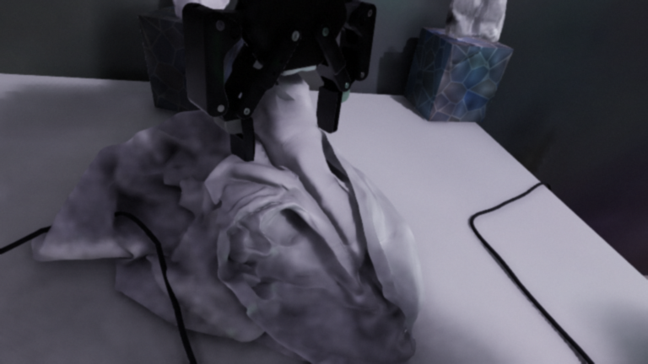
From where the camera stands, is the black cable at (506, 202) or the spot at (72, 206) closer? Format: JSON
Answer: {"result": "spot at (72, 206)"}
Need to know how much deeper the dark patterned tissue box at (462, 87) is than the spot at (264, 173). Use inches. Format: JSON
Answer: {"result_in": 12.0}
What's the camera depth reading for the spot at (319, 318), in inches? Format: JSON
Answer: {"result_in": 8.9}
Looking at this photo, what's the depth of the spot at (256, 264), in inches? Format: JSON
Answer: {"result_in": 9.0}
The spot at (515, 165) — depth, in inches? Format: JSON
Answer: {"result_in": 18.9}
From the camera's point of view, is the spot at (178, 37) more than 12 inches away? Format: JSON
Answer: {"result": true}
